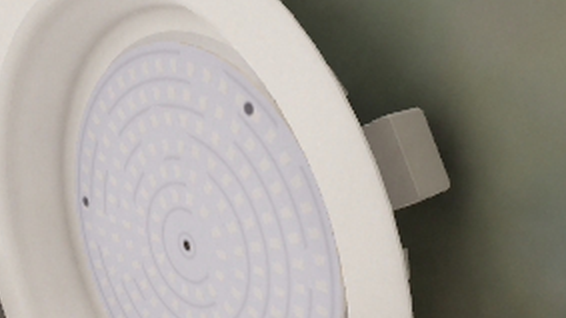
(1) What is the distance between the camera and the spot at pixel 55,51? Give it in cm. No need to be exact. Leave out the unit.
Solution: 21
(2) What distance is the spot at pixel 311,197 from the camera at? Give it in cm. No need to be exact. Leave out the unit.
Solution: 17
(3) What's the as-the-crow-flies distance from the spot at pixel 311,197 to the spot at pixel 47,103? Give it in cm. No need to be exact. Leave out the unit.
Solution: 10
(4) What's the depth to the spot at pixel 49,145? Give it in cm. No need to be exact. Leave out the unit.
Solution: 24
